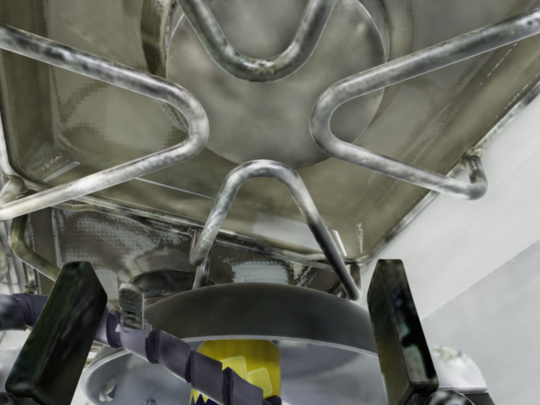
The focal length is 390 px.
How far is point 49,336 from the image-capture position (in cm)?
9.6

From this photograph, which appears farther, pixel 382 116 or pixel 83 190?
pixel 382 116

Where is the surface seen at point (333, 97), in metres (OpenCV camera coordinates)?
(0.021, -0.035, 0.128)

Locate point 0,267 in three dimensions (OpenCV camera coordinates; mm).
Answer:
(-173, 42, 249)

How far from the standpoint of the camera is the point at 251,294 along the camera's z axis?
18.4cm

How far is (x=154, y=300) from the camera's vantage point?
0.288m

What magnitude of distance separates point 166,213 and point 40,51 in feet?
0.403

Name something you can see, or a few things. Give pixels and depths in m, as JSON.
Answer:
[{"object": "grate", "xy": [306, 205], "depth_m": 0.167}]

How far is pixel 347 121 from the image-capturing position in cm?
16.4

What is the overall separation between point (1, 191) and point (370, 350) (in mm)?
192

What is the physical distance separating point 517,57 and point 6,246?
0.988 feet

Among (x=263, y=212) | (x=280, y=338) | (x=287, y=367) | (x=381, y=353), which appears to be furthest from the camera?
(x=287, y=367)

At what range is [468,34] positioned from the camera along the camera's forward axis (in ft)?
0.376

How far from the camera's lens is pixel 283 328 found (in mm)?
165

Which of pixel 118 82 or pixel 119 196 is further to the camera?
pixel 119 196

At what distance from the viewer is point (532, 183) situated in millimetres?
193

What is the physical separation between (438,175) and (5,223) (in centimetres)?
24.6

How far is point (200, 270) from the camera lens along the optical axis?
22.6 centimetres
